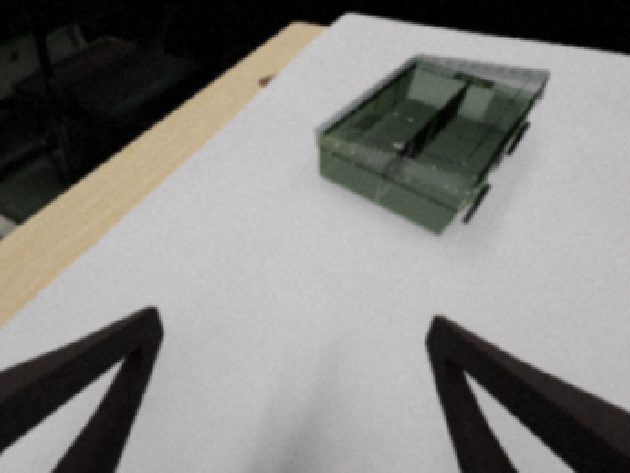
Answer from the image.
Input: Is the surface at (212, 37) less than 70 centimetres away from where the picture was taken?
Output: No.
Input: Is the surface at (26, 371) less than 2.4 centimetres away from where the picture was taken?
Output: No.
Input: Is the surface at (325, 2) less than 70 centimetres away from where the picture was taken?
Output: No.
Input: Is the surface at (30, 294) less than 40 centimetres away from where the picture was taken?
Output: Yes.
Input: Is the surface at (483, 422) less than 20 centimetres away from where the picture was taken?
Output: Yes.
